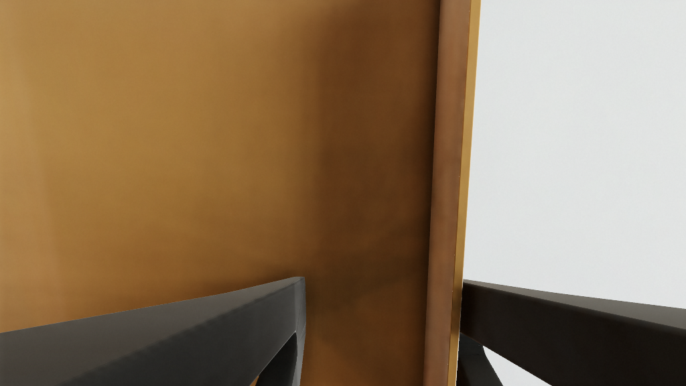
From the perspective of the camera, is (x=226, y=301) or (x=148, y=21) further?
(x=148, y=21)

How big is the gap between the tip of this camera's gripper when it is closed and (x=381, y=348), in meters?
0.015

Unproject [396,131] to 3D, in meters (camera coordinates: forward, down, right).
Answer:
(0.071, -0.014, 0.012)

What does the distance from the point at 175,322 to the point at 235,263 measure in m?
0.055

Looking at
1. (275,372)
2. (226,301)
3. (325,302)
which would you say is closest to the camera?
(226,301)

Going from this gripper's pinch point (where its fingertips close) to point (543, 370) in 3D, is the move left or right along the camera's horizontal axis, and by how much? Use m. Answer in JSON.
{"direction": "right", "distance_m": 0.017}

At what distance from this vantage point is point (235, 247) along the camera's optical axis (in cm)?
7.7

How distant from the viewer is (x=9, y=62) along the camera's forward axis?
0.071 metres

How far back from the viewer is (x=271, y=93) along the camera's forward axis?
0.071 m

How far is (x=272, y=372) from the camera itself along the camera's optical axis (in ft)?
0.194

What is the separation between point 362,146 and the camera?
0.072 meters

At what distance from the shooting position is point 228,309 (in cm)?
3.1

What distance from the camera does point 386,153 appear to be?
0.072 m

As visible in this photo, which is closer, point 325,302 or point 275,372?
point 275,372

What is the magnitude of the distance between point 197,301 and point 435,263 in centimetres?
5.0

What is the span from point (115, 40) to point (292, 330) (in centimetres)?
7.4

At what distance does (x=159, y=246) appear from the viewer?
0.255ft

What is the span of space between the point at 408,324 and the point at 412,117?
5.2 cm

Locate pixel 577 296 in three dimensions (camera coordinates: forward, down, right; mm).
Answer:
(40, 13, 31)

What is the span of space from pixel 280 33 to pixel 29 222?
0.079m

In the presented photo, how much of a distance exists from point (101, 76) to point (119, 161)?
0.020m

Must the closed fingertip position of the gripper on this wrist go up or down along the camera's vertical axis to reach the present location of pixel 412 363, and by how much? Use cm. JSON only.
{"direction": "down", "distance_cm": 1.8}

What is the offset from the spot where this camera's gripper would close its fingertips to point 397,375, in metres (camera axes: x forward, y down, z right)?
(0.005, 0.022, 0.008)

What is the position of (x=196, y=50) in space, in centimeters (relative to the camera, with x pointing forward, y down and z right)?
(6.9, -3.2, -3.3)

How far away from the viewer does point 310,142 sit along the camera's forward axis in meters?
0.072

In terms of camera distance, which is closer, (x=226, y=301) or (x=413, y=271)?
(x=226, y=301)

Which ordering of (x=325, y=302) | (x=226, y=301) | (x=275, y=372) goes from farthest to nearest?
(x=325, y=302), (x=275, y=372), (x=226, y=301)
